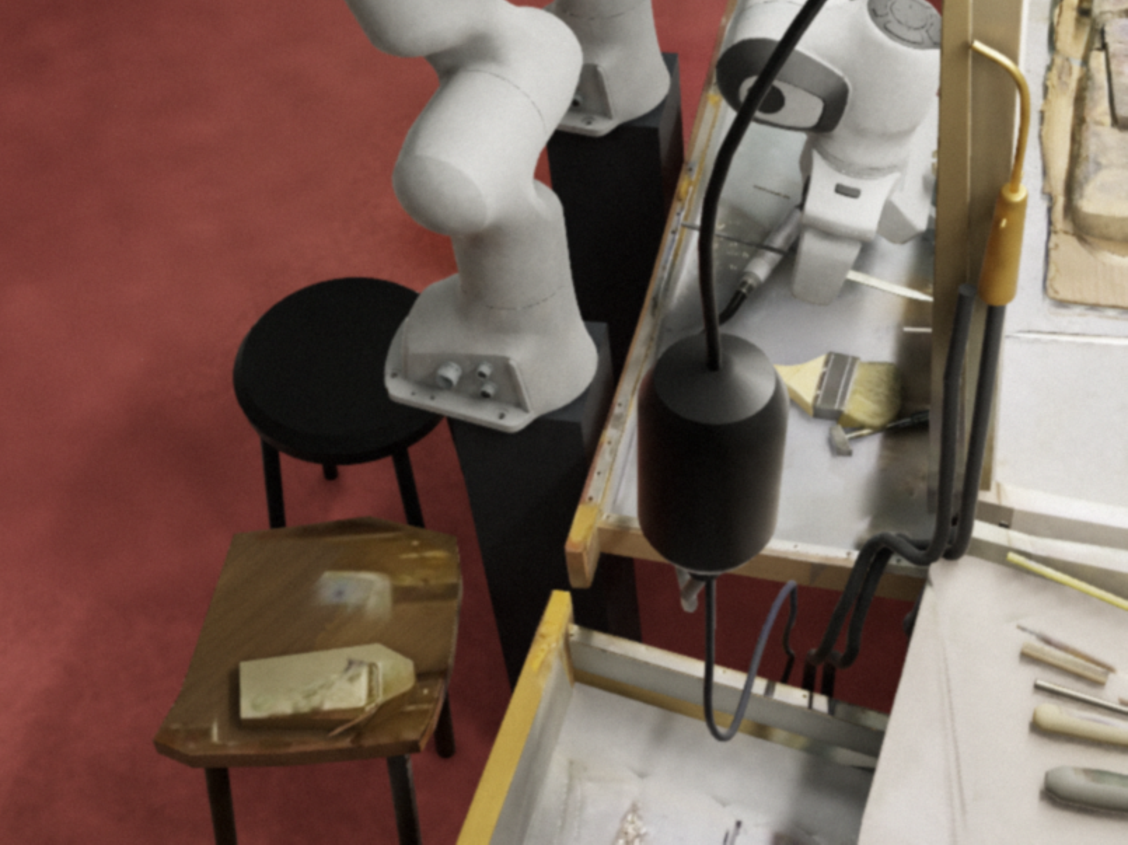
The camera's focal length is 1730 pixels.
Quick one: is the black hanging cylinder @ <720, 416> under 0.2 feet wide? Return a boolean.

false

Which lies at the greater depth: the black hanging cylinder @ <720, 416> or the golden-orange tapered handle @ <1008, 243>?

the golden-orange tapered handle

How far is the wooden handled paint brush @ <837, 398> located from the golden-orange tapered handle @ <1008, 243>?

approx. 2 feet

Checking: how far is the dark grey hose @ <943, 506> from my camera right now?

approx. 4 feet

